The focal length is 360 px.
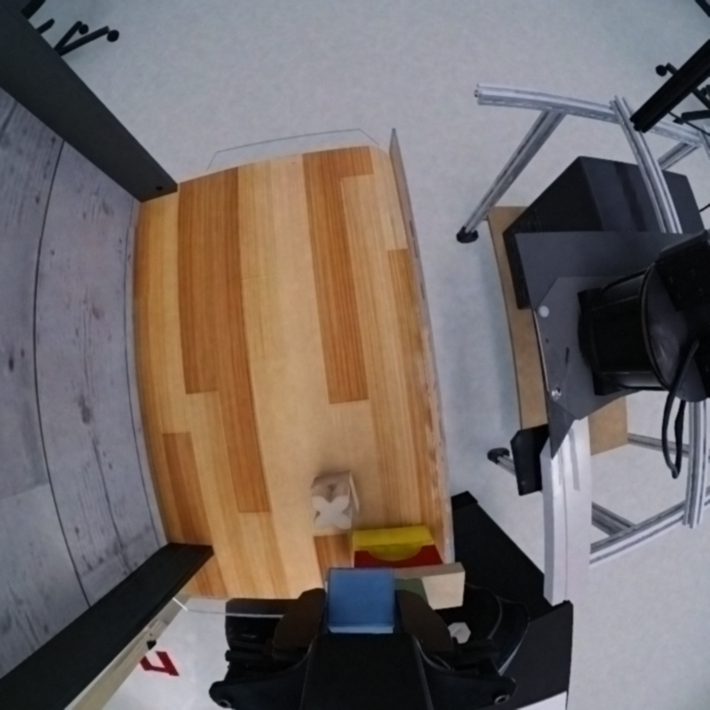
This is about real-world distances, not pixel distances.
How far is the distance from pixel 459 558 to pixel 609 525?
271 millimetres

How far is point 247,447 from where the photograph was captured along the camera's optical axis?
275 mm

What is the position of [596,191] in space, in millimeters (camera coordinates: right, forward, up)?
(304, 353, 205)

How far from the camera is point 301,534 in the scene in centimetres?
27.0

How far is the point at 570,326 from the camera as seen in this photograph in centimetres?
25.7

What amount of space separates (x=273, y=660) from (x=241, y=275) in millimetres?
264

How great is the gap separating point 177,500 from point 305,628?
218 mm

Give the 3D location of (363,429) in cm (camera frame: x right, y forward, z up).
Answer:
(0.7, 27.5, -5.7)

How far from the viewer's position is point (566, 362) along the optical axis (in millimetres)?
256

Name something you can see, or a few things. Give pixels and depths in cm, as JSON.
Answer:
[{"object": "wooden plus-shaped block", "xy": [322, 495], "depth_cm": 21.8}, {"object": "natural wood plank", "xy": [448, 581], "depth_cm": 19.3}, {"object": "blue triangular block", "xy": [372, 600], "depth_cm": 13.1}, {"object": "red arch block", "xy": [424, 554], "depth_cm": 22.3}]

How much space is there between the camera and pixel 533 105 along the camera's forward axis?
319mm

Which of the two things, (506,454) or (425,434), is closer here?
(425,434)

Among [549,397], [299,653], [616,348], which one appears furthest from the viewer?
[549,397]

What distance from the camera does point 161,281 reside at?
0.28 meters

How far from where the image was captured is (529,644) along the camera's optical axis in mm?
311

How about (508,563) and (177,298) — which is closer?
(177,298)

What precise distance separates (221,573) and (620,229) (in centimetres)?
58.0

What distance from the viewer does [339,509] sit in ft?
0.71
